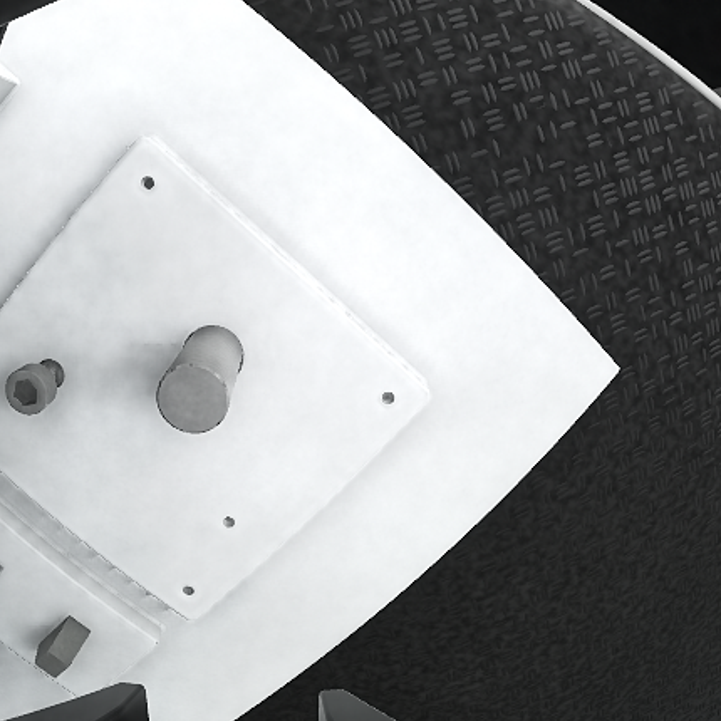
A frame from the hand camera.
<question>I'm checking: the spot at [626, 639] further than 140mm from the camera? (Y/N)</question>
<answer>Y</answer>
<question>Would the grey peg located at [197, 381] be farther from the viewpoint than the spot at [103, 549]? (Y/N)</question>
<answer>N</answer>
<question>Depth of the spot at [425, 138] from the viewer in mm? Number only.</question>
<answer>173</answer>
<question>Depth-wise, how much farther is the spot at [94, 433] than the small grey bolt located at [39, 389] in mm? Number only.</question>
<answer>23</answer>
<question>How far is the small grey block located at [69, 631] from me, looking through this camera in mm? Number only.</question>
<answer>177</answer>
